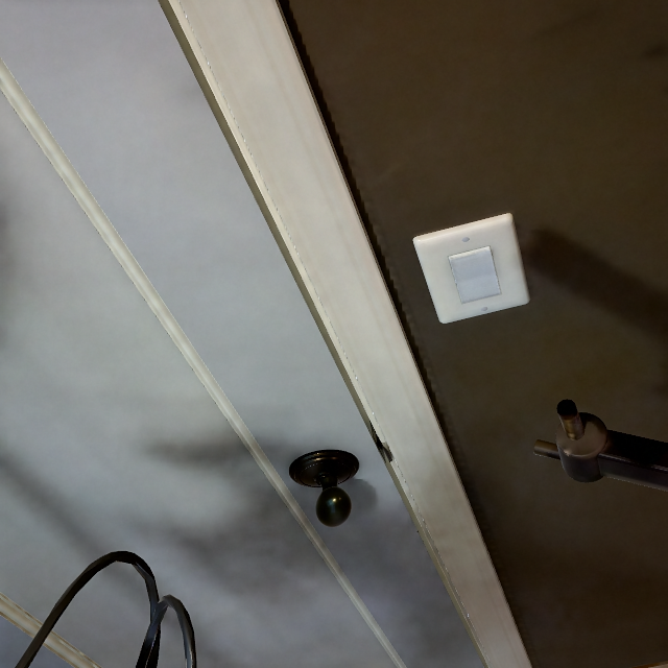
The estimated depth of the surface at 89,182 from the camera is 32.0 inches.
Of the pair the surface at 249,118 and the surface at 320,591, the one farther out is the surface at 320,591.
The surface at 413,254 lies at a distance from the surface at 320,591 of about 26.5 inches.
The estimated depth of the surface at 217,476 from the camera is 47.2 inches.
